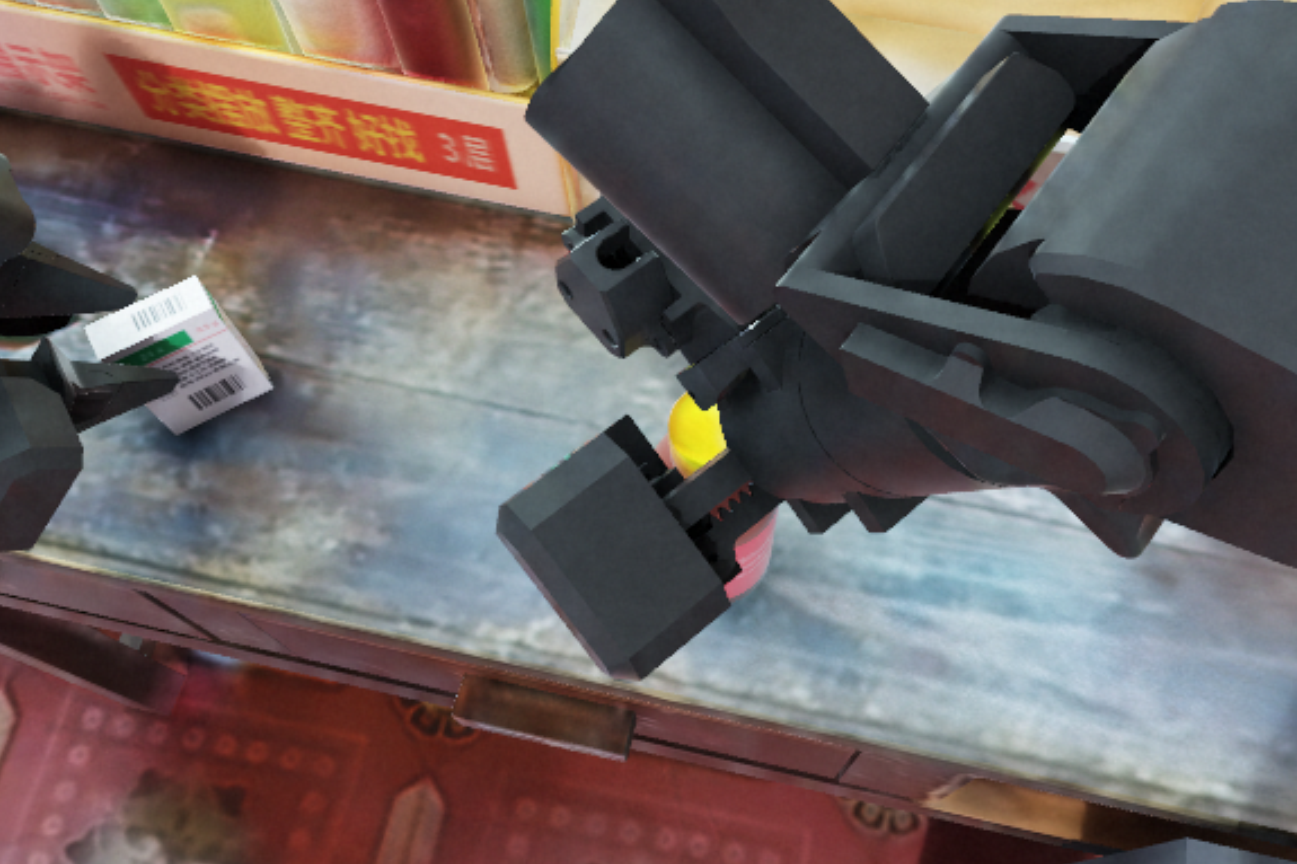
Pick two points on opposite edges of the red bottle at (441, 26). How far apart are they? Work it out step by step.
Real size ≈ 4.0 cm
Edge pixels: (392, 40), (471, 18)
Size in pixels = √((471 − 392)² + (40 − 18)²) = 82 px
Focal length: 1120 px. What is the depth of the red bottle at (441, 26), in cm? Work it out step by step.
Depth = focal length × real size / size in pixels = 1120 × 4.0 / 82 = 54.6 cm
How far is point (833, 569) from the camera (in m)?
0.540
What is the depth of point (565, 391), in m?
0.577
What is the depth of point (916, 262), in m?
0.189
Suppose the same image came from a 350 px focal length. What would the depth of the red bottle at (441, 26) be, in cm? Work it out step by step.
Depth = focal length × real size / size in pixels = 350 × 4.0 / 82 = 17.1 cm
